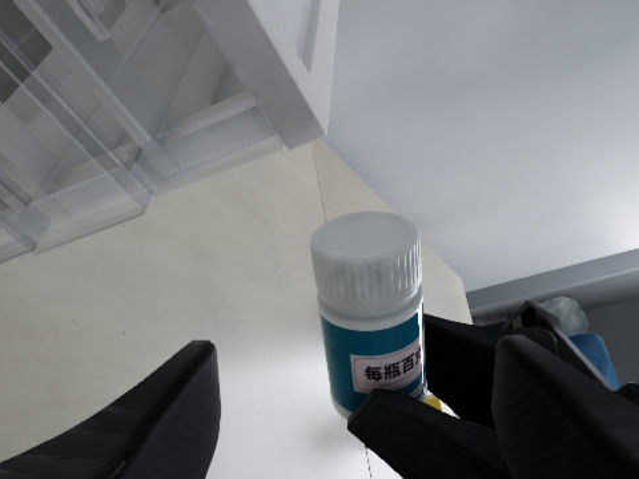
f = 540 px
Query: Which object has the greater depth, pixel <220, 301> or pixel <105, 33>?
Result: pixel <220, 301>
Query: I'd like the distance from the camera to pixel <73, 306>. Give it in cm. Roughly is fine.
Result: 38 centimeters
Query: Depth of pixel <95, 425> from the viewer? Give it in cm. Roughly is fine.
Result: 8 centimeters
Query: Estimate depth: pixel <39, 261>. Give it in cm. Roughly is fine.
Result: 36 centimeters
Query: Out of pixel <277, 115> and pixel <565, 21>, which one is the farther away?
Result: pixel <565, 21>
